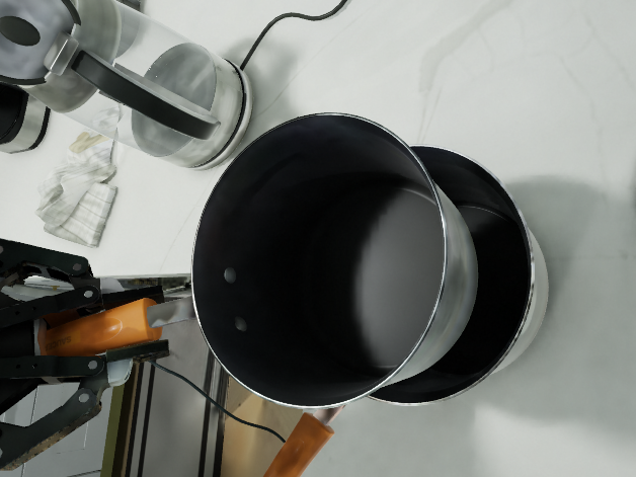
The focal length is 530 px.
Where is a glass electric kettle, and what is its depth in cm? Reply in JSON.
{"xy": [122, 85], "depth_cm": 51.0}
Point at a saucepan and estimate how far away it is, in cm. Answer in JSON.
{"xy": [349, 275], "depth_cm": 40.7}
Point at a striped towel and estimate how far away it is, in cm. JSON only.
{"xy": [89, 209], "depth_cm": 81.3}
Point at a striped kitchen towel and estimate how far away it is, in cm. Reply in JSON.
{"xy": [83, 168], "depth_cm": 83.2}
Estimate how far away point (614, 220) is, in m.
0.45
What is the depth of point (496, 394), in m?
0.47
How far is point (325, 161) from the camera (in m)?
0.38
